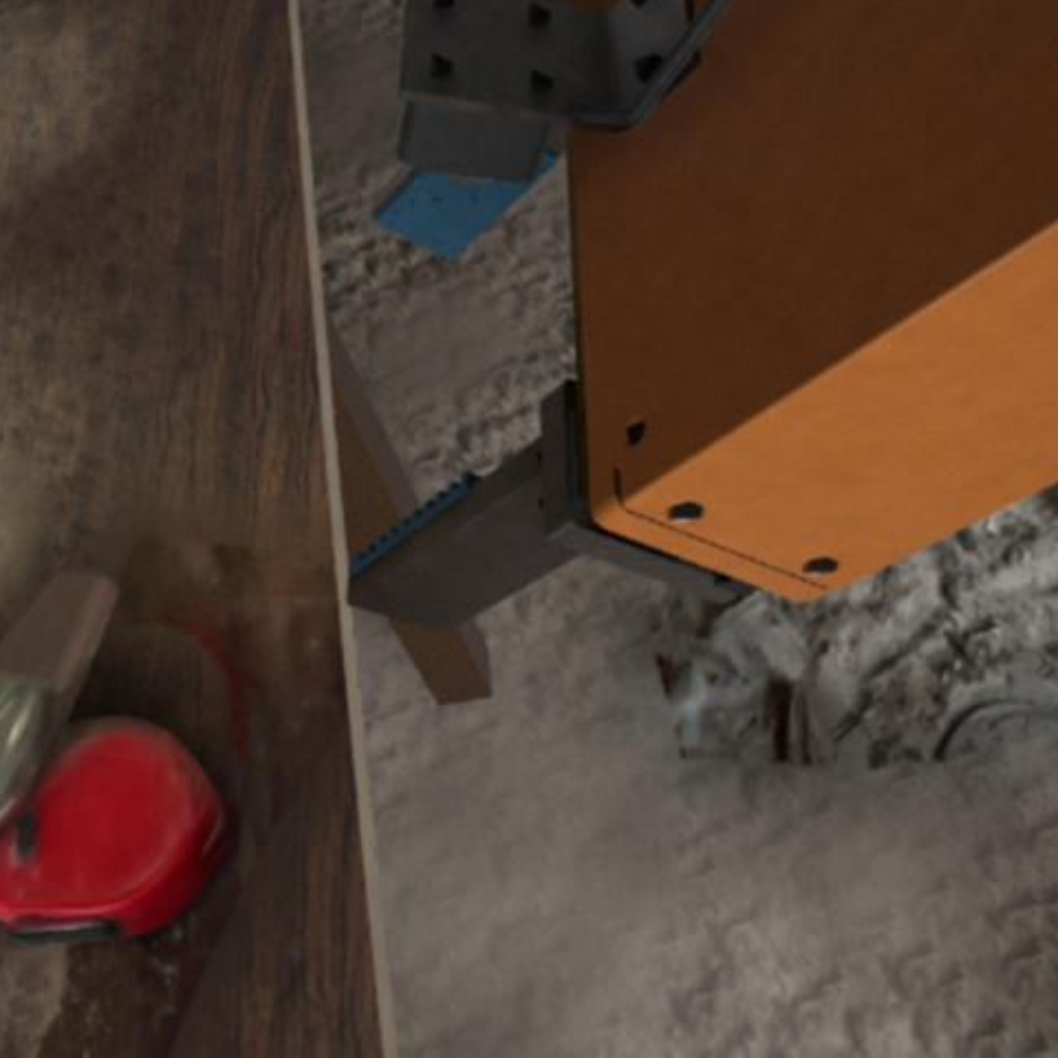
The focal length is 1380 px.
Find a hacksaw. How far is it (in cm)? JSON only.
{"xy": [47, 649], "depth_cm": 44.1}
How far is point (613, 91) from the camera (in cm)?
22.0
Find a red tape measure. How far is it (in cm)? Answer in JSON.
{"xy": [115, 867], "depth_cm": 40.7}
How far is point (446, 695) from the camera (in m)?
1.230
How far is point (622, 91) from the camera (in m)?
0.219
